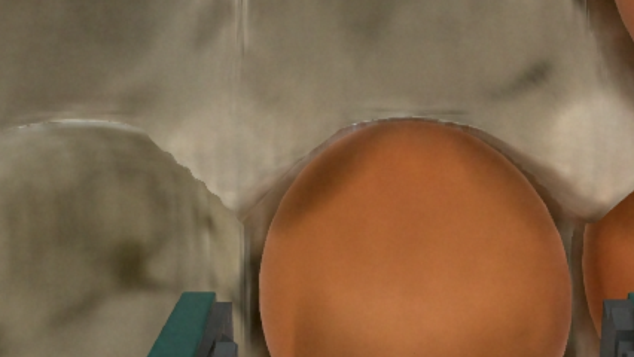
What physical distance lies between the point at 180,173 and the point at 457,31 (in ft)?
0.167

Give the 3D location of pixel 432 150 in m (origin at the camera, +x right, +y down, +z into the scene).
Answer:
(0.016, -0.004, 0.158)

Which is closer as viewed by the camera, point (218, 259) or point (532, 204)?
point (532, 204)

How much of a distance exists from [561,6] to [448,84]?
20 mm

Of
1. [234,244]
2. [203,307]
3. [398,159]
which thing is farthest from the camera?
[234,244]

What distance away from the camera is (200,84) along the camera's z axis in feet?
0.517

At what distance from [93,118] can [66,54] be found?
0.67 inches

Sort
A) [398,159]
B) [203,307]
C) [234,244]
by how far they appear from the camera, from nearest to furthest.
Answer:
[203,307], [398,159], [234,244]

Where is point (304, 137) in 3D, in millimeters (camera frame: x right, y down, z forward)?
(-2, -5, 151)

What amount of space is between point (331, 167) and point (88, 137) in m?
0.046

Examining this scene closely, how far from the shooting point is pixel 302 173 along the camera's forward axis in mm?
169

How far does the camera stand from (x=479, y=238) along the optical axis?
0.148 meters

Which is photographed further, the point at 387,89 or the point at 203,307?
the point at 387,89

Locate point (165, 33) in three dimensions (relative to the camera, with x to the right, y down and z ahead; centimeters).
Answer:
(-2.3, -2.2, 17.7)

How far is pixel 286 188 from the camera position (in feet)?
0.577

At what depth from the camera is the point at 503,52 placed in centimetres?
16.8

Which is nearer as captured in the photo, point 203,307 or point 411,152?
point 203,307

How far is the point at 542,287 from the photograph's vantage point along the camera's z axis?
0.151 m

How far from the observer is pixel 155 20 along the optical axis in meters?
0.181

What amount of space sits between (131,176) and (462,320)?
0.245 feet

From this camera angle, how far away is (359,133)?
0.554ft

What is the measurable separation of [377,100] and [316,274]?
3.1 centimetres

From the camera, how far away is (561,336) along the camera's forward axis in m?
0.156
